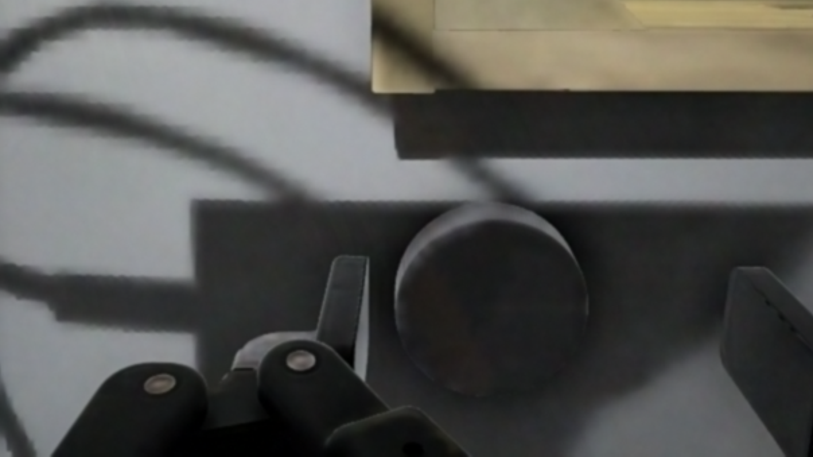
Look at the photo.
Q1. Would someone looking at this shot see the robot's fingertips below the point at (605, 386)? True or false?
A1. False.

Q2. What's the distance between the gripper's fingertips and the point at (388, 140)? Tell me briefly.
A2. My estimate: 0.045 m.

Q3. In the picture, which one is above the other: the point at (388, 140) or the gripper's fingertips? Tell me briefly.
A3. In the picture, the point at (388, 140) is above the gripper's fingertips.

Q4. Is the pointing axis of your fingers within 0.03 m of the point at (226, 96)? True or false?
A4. False

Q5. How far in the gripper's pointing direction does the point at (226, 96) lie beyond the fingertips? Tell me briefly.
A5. Around 0.005 m to go.

